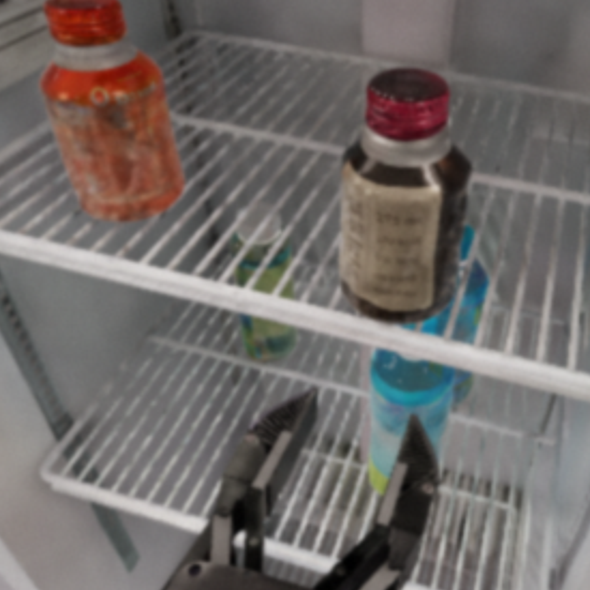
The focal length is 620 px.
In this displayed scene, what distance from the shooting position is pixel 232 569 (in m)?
0.287

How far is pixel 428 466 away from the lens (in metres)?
0.337

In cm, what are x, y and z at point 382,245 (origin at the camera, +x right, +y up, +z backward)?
(4.4, 2.5, -29.6)

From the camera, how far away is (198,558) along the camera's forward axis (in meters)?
0.313

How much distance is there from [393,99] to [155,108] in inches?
6.75

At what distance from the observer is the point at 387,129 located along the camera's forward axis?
0.872 feet

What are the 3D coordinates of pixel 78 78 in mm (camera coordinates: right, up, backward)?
(-111, 119, -352)

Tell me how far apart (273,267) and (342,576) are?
1.110 feet

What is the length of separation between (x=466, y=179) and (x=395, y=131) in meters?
0.045

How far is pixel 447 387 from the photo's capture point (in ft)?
1.506

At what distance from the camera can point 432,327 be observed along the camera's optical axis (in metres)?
0.435

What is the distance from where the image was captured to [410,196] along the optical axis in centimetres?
27.4

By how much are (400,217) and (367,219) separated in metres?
0.017

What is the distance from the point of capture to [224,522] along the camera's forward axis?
32.5 centimetres

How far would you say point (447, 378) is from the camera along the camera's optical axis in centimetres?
45.8

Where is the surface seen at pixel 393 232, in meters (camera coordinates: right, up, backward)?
(0.048, 0.031, -0.288)
